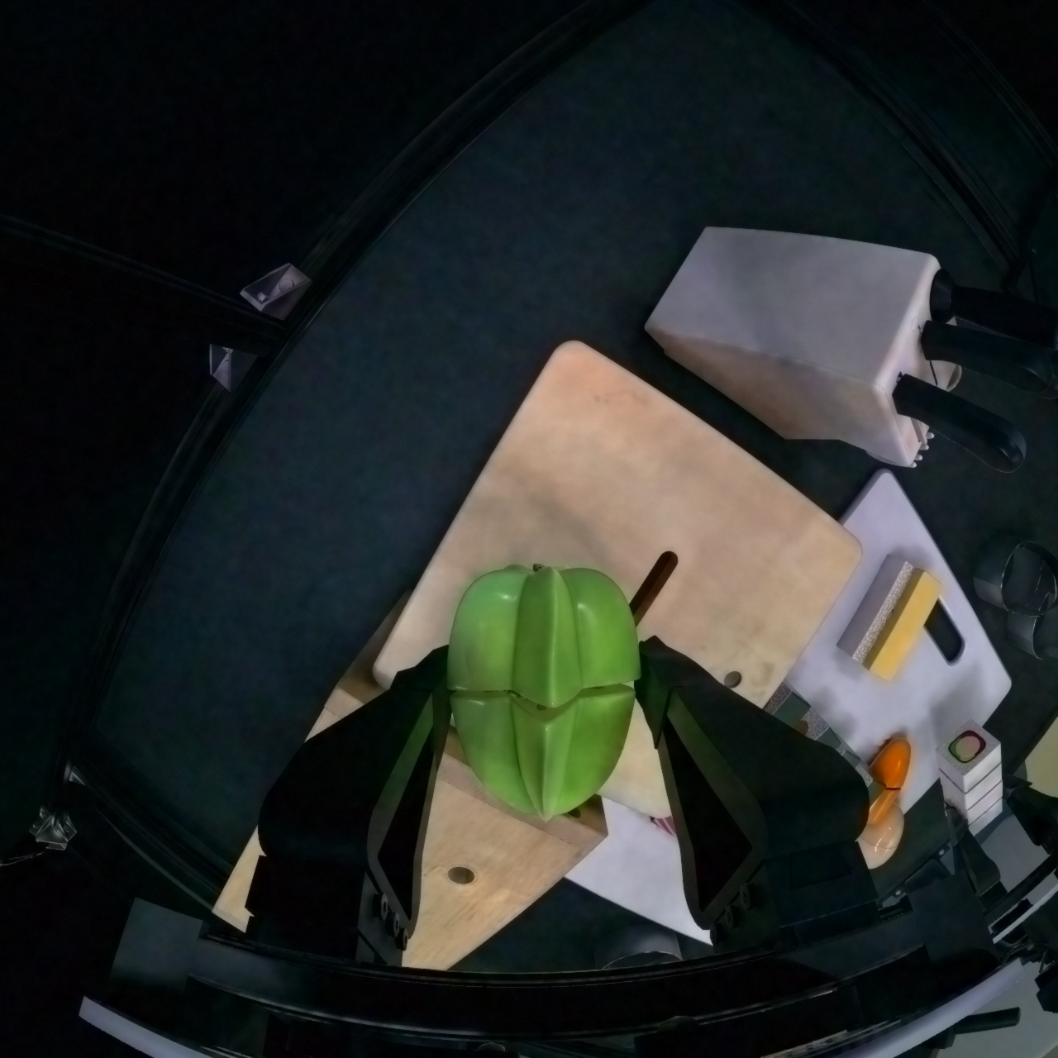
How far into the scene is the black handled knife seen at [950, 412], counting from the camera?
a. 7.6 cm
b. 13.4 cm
b
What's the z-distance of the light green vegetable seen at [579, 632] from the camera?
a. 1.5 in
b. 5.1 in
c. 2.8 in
b
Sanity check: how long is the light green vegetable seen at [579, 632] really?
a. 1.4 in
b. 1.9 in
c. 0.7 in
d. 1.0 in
b
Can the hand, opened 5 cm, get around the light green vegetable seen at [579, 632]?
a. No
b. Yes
b
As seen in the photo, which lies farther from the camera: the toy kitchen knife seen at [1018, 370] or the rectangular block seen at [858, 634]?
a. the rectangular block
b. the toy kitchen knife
a
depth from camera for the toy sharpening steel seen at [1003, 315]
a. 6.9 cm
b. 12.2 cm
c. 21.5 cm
b
